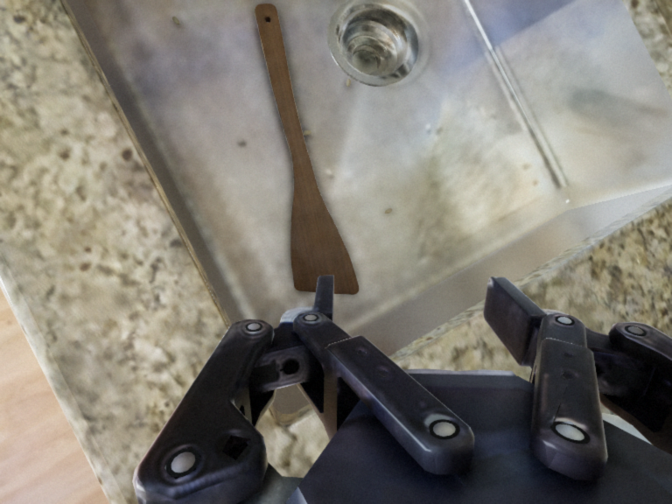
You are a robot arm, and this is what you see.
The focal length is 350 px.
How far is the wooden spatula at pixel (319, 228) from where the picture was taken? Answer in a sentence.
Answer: Its depth is about 37.6 cm.
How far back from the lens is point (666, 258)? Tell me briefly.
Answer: Maybe 25.9 cm.
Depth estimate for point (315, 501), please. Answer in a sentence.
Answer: That's 6.2 cm.
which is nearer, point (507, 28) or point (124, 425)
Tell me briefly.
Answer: Closer: point (124, 425)
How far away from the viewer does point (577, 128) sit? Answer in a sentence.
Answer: That's 38.8 cm.
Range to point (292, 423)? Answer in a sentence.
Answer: It's about 20.5 cm away.
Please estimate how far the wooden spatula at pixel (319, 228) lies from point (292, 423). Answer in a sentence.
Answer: They're about 21.2 cm apart.
